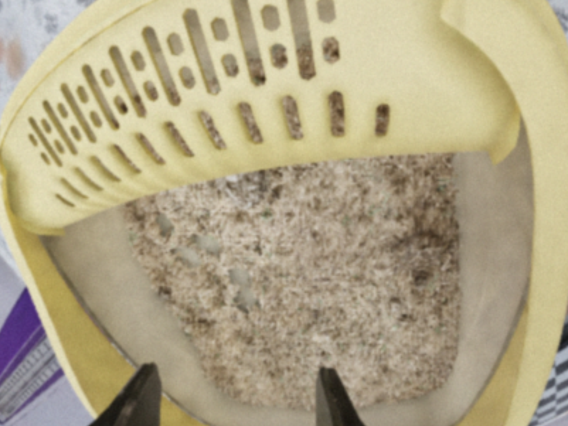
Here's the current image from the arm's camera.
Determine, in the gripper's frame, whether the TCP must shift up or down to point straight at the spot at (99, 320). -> Down.
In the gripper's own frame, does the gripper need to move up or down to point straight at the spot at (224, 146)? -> Up.
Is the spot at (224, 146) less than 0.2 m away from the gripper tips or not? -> Yep.
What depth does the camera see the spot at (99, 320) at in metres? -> 0.191 m.
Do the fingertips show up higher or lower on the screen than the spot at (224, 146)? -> Lower.
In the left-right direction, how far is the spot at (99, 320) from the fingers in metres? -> Left: 0.115 m.
